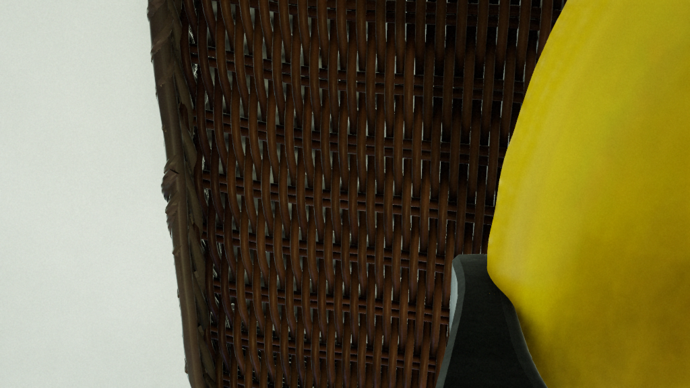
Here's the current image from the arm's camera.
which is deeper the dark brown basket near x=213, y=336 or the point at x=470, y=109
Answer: the dark brown basket near x=213, y=336
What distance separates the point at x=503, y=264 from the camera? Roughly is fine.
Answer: 10 centimetres
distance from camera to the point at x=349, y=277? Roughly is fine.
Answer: 23 centimetres
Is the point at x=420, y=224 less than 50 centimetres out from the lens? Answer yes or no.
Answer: yes
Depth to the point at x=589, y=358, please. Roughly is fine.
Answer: 9 centimetres
